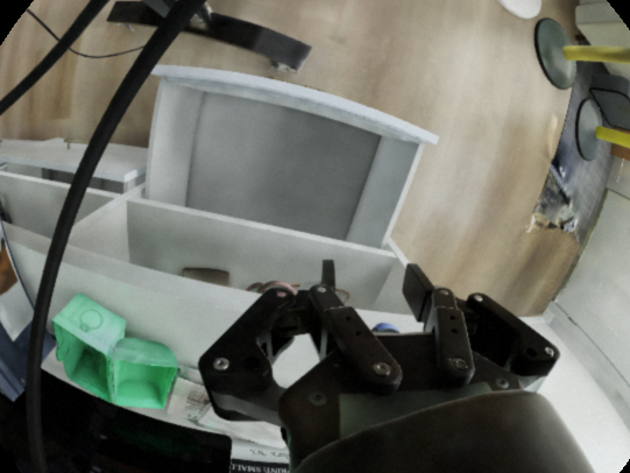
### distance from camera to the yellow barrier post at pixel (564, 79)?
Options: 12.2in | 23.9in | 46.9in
23.9in

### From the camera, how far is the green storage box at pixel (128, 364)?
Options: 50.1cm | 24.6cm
24.6cm

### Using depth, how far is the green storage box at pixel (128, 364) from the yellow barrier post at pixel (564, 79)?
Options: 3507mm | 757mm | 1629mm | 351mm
1629mm

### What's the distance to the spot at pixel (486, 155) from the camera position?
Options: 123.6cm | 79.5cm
79.5cm

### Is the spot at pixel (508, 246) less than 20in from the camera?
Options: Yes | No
No

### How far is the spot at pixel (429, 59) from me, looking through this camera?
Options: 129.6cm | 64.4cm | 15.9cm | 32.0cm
64.4cm

